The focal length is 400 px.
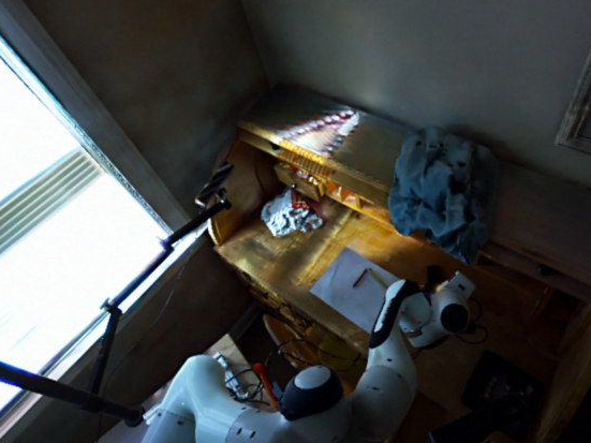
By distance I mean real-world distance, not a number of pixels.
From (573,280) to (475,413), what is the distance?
44.1 centimetres

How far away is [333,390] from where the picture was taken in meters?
0.74

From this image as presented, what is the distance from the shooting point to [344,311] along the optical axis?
1.36 metres

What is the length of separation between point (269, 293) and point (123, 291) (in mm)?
517

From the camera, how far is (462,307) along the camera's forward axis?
3.111 ft

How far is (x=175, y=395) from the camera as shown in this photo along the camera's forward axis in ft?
2.99

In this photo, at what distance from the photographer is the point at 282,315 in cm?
186.7

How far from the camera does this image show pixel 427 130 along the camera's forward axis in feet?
3.49

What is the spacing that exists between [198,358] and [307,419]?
1.062 ft

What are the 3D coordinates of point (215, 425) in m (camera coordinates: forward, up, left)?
(0.806, -0.371, 0.138)

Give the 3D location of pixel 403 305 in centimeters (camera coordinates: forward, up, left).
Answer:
(97.4, -19.6, -27.8)

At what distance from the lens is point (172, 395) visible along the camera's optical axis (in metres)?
0.92

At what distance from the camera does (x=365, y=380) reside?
2.654ft

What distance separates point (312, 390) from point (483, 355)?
0.66 meters
